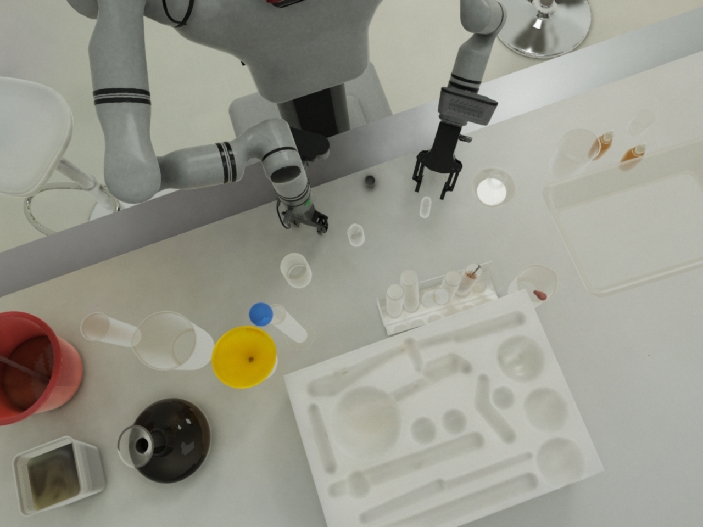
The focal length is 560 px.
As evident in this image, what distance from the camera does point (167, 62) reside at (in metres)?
2.20

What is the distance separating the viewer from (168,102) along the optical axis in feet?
7.08

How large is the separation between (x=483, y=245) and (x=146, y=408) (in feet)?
2.40

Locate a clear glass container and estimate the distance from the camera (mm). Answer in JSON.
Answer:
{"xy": [483, 193], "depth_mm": 1138}

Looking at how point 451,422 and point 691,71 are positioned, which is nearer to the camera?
point 451,422

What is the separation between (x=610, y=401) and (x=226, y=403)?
29.05 inches

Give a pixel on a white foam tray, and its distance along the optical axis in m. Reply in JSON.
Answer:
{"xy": [403, 413], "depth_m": 0.933}

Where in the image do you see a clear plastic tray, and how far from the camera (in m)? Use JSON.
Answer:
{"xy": [615, 216], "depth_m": 1.150}

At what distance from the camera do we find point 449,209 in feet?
3.87

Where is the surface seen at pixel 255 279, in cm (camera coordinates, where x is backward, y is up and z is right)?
(-116.7, -3.4, -20.0)

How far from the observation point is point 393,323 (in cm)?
112.3

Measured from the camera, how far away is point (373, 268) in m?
1.16

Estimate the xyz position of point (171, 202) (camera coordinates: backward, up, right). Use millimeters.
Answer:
(-1229, 133, -394)

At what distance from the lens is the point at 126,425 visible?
1.11 metres

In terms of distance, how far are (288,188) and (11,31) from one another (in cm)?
207.3

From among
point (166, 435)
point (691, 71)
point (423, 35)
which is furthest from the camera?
point (423, 35)

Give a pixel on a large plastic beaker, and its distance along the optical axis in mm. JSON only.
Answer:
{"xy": [182, 351], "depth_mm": 1137}

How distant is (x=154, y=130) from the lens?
213.0cm

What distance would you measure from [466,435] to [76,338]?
31.61 inches

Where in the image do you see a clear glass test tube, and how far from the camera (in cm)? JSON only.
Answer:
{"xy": [396, 296], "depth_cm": 106.5}

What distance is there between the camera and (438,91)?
6.871 ft

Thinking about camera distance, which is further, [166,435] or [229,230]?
[229,230]

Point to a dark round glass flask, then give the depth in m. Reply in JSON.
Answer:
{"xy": [143, 445], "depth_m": 0.957}
